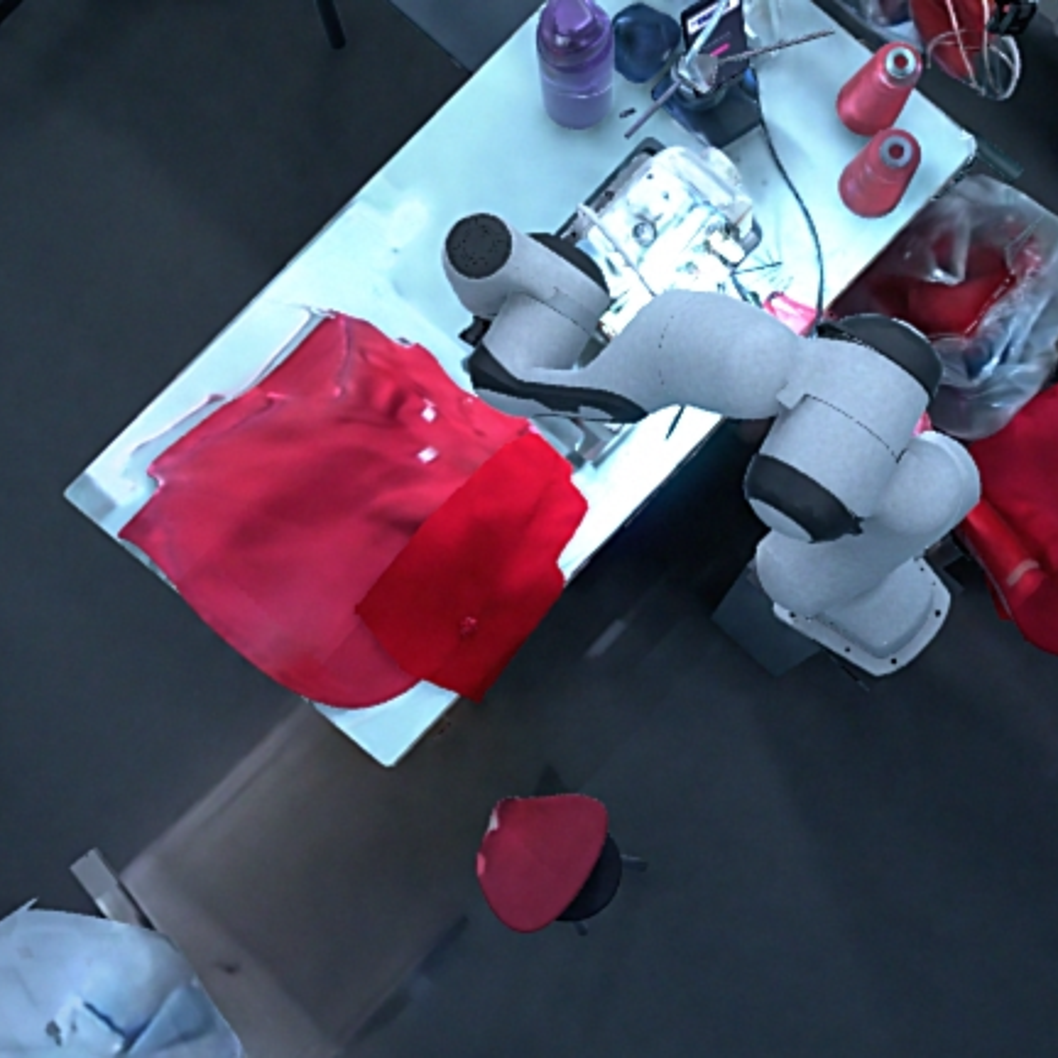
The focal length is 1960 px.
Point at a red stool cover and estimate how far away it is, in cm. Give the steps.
Position in the image: (544, 851)
Endpoints: (511, 929), (559, 796)
Size in the image = sqrt((559 - 511)**2 + (929 - 796)**2) = 141 px
True size ~ 19.1 cm
Depth = focal length * true size / size in the image = 1960 * 19.1 / 141 = 265.5 cm
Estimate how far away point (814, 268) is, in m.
2.46
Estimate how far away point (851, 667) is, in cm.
237.7
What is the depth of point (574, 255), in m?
2.01
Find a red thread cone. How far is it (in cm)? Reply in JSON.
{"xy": [868, 182], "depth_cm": 234.5}
